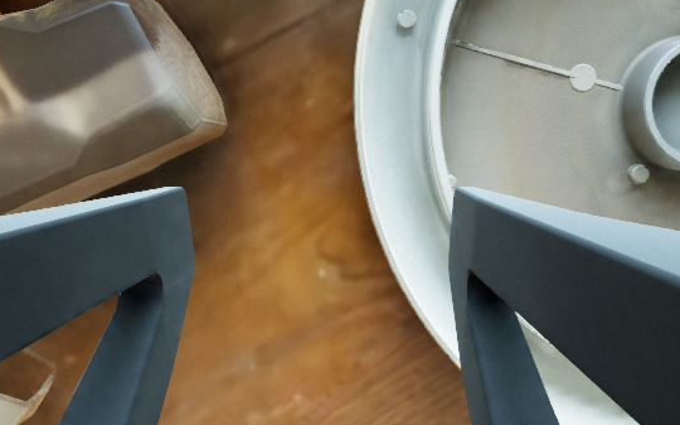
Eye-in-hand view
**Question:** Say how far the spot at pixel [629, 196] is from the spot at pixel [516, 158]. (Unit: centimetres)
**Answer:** 3.6

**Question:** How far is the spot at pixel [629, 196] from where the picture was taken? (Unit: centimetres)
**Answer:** 17.6

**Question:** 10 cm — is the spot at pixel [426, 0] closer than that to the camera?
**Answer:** no

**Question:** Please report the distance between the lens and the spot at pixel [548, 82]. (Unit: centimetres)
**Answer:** 17.3

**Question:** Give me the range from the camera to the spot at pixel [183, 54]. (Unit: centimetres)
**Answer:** 15.6

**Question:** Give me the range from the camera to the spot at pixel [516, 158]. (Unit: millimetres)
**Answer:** 175

